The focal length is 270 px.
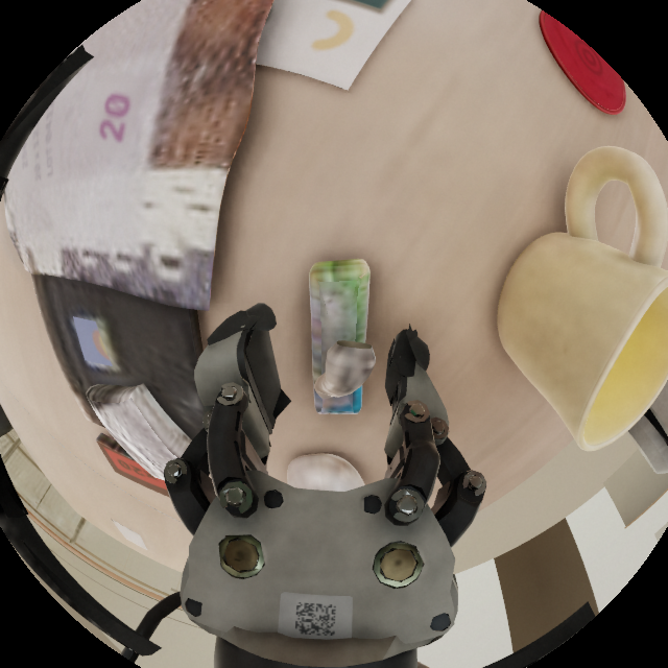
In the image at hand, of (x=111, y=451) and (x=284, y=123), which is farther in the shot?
(x=111, y=451)

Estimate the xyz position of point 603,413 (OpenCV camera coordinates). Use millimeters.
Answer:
(152, 45, 89)

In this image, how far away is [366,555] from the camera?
0.05m

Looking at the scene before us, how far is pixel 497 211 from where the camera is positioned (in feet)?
0.36

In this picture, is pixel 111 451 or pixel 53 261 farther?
pixel 111 451

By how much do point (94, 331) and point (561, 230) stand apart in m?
0.33

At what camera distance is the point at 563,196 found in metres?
0.10

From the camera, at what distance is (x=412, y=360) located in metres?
0.11

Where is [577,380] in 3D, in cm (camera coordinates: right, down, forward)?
(9.2, 1.7, 6.9)

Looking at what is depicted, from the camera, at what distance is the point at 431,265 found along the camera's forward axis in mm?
128

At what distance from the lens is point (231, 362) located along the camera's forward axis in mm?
83

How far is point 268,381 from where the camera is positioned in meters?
0.11

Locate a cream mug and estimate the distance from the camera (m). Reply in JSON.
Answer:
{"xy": [590, 352], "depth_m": 0.064}

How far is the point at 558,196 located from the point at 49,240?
1.104ft

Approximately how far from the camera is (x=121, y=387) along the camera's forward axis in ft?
0.53

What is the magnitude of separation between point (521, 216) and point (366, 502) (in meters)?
0.15

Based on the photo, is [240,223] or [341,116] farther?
[240,223]

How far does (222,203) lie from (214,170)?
0.02 m
